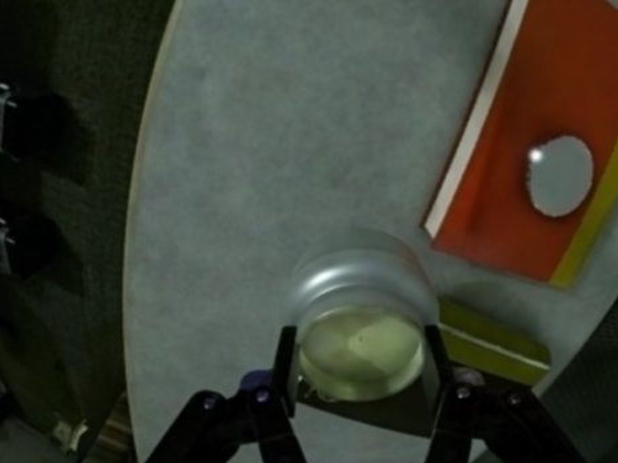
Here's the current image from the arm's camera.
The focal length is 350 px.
**Question:** Depth reading at the surface at [327, 259]?
**Answer:** about 15.2cm

**Question:** Tell me how far into the scene the candle jar at [365, 284] sits, measured from the camera.
**Answer:** about 14.4cm

**Question:** What's the distance from my viewpoint to the silver candle lid at [567, 158]?
**Answer:** about 19.6cm

**Question:** From where the camera stands, is the red book at [551, 75] or the surface at [322, 407] closer?
**Answer:** the red book at [551, 75]

